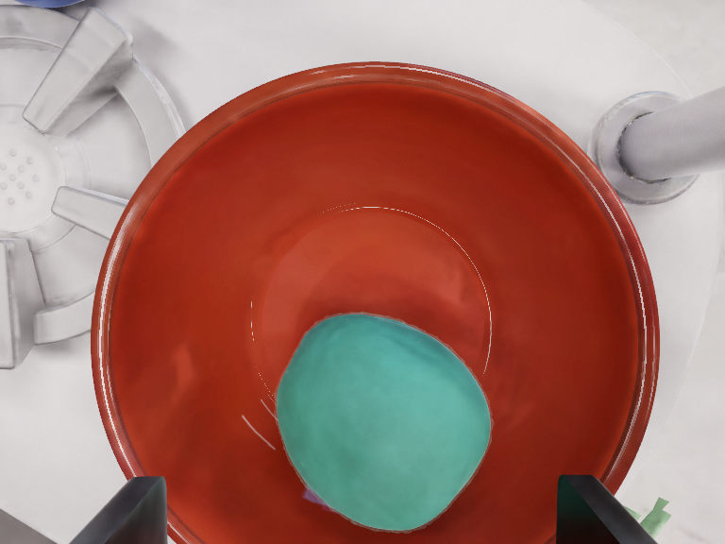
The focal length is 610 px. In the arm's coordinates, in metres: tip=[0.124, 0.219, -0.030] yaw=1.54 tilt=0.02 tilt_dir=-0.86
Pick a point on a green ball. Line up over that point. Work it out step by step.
Green ball: at (388, 444)
Spot straight below the gripper: (365, 439)
Offset right in the image ≈ 0.006 m
Offset up in the image ≈ -0.001 m
Image right, in the arm's axes = (cos(yaw), sin(yaw)) = (cos(1.54), sin(1.54)) = (0.031, 1.000)
Image up, in the arm's axes = (-sin(yaw), cos(yaw)) = (-1.000, 0.031)
Move = offset right × image right + offset up × image up = 0.006 × (0.031, 1.000) + (-0.001) × (-1.000, 0.031) = (0.001, 0.006) m
Goal = tip + move = (0.124, 0.219) + (0.001, 0.006) = (0.125, 0.225) m
Distance to move = √(0.001² + 0.006²) = 0.006 m
Already lined up (within 0.02 m)? 0.006 < 0.02, so yes
